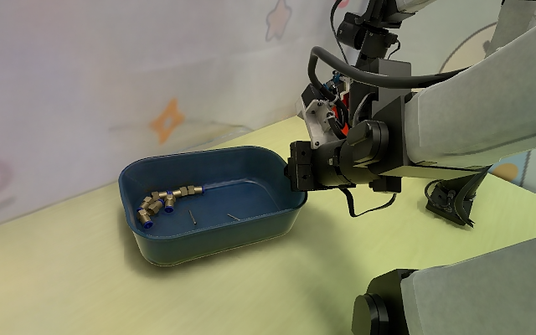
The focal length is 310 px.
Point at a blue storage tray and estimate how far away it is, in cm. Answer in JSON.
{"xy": [268, 204], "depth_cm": 51.9}
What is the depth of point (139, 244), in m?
0.372
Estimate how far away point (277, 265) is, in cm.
42.1
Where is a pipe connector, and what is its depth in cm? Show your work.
Pixel: (144, 214)
Edges: (139, 210), (150, 227)
Span in pixels = sqrt((150 - 139)^2 + (227 - 210)^2) = 20 px
Actual span ≈ 3.0 cm
Depth = focal length * actual span / span in pixels = 310 * 3.0 / 20 = 46.5 cm
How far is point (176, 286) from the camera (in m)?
0.373
